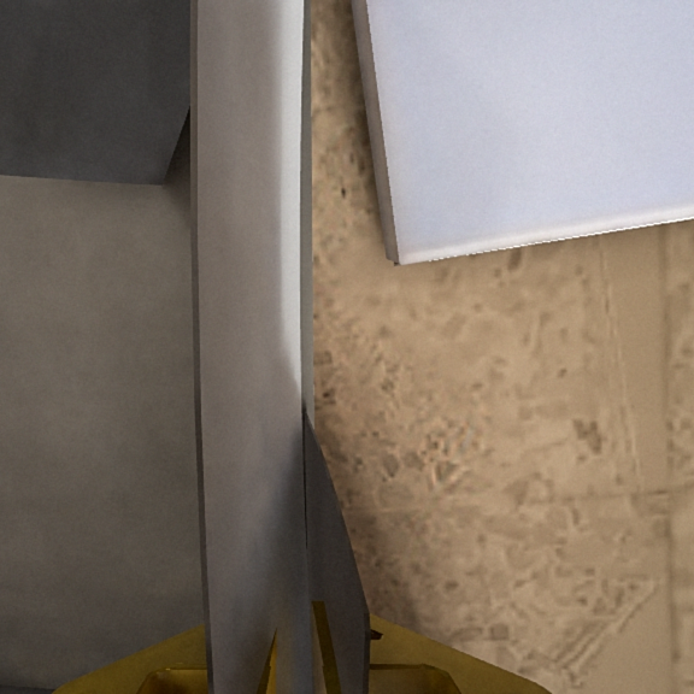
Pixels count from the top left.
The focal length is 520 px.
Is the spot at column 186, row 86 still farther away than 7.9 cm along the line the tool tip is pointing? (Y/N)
N

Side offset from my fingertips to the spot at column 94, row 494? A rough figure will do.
5 cm left

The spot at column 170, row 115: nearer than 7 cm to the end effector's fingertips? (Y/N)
N

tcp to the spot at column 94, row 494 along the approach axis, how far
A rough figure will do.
4 cm

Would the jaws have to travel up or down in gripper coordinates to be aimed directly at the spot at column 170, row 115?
up

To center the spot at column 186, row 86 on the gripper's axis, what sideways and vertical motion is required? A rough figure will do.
2 cm left, 9 cm up

